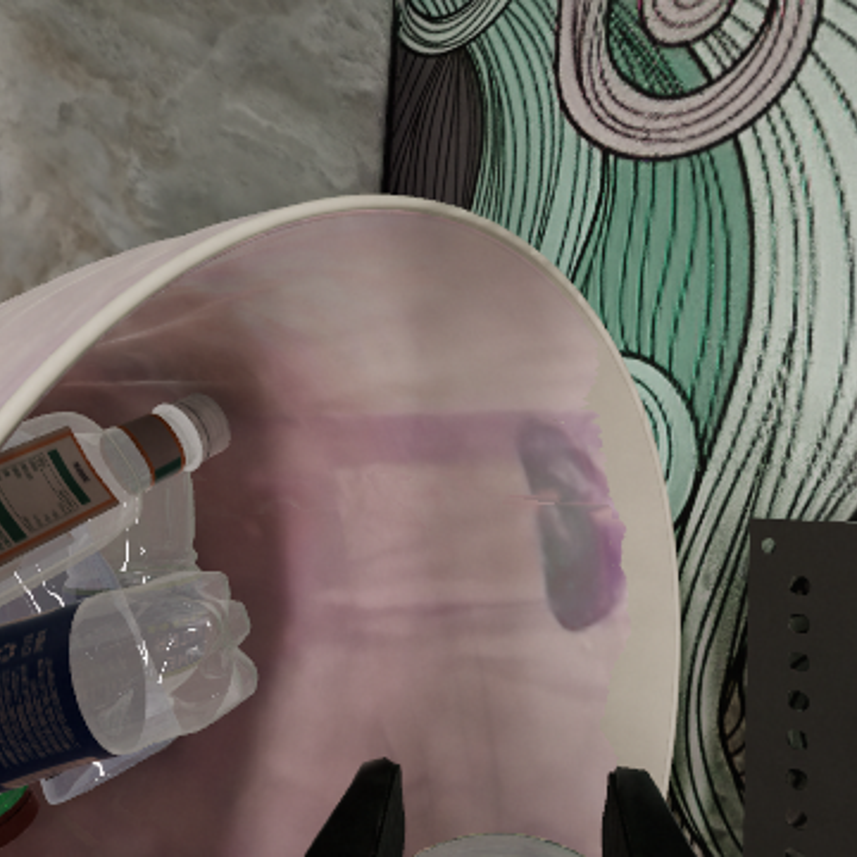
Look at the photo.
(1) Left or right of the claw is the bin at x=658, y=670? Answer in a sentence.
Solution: From the hand's current position, the bin at x=658, y=670 is to the right.
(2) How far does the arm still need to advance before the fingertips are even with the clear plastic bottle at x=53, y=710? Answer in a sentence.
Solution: In the gripper's forward direction, the gap from the tips to the clear plastic bottle at x=53, y=710 measures 10.2 centimetres.
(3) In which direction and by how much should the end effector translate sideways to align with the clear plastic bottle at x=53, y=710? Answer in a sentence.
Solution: Lining my fingers up with the clear plastic bottle at x=53, y=710 takes a sideways move of 14.4 centimetres to the left.
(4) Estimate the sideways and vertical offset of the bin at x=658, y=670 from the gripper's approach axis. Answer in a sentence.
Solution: To line the gripper up with the bin at x=658, y=670 in its own frame, it should move 5.9 centimetres to the right and 13.1 centimetres down.
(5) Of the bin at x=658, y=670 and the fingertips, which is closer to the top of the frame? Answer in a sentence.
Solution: The bin at x=658, y=670 is nearer the top of the frame than the fingertips.
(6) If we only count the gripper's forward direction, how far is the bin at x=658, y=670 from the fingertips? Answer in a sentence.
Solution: Depth-wise, along the approach, the bin at x=658, y=670 lies in front of the fingers by 15.0 centimetres.
